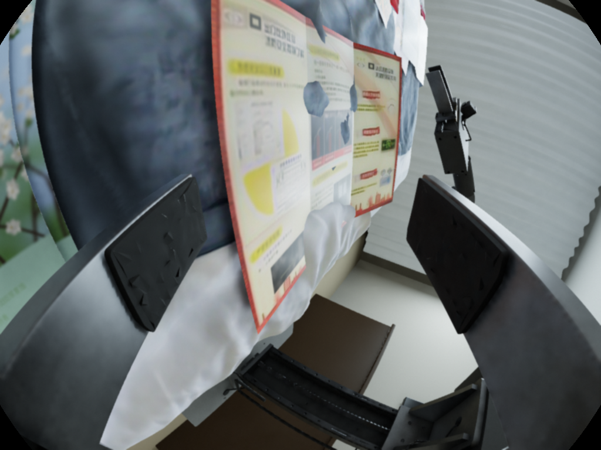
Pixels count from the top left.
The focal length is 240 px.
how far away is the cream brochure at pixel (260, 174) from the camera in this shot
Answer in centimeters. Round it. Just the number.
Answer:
13
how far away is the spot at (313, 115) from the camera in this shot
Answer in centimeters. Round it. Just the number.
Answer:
17
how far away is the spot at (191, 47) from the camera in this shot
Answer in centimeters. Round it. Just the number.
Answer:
9
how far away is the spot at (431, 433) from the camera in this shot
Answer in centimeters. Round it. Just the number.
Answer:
37
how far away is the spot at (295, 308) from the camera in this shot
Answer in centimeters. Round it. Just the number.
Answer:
22
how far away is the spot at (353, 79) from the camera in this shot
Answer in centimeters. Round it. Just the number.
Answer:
21
